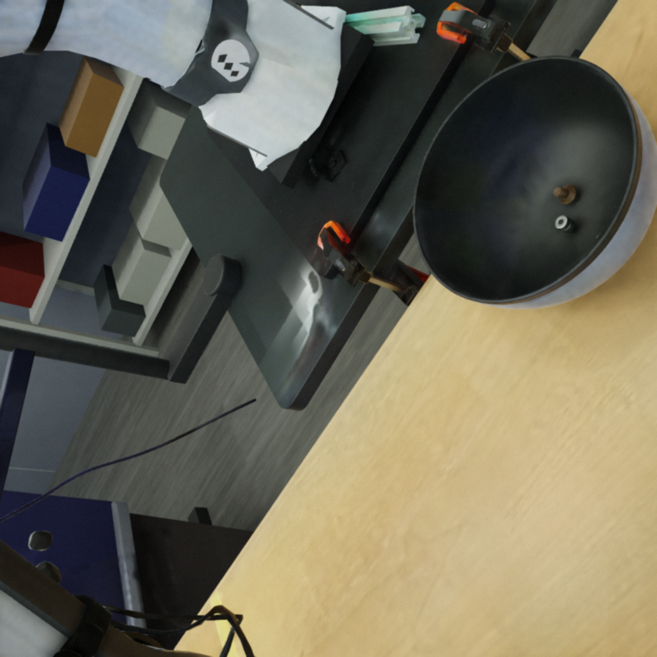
Of the two, the spot at pixel (x=268, y=405) and the spot at pixel (x=479, y=230), which is closest to the camera?
The spot at pixel (x=479, y=230)
How far off is the spot at pixel (x=181, y=381) from whoever took this picture?
About 86.9 centimetres
Let me know the depth of the spot at pixel (x=251, y=505).
About 206.1 centimetres
Camera-to-spot at pixel (x=307, y=185) range?
About 71.2 centimetres
how far is the spot at pixel (x=268, y=405) from the spot at pixel (x=412, y=398) in real life
About 156.7 centimetres
Say which is more distant from the camera: the spot at pixel (x=412, y=398) or the spot at pixel (x=503, y=609).
The spot at pixel (x=412, y=398)
